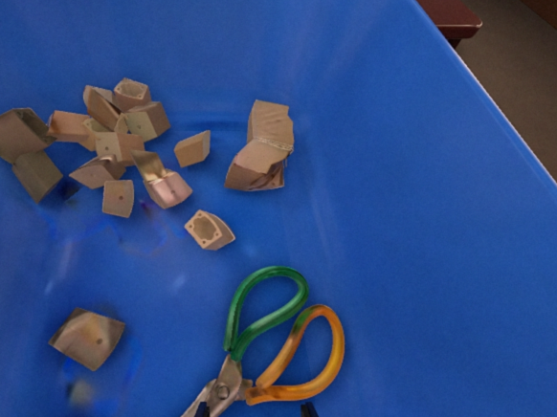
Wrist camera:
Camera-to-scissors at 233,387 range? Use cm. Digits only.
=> 17.7
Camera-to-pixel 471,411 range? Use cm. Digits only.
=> 15.5
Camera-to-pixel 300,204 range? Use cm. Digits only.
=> 30.2
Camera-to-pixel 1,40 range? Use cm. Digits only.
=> 21.9
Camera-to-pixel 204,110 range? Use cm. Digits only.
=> 34.6
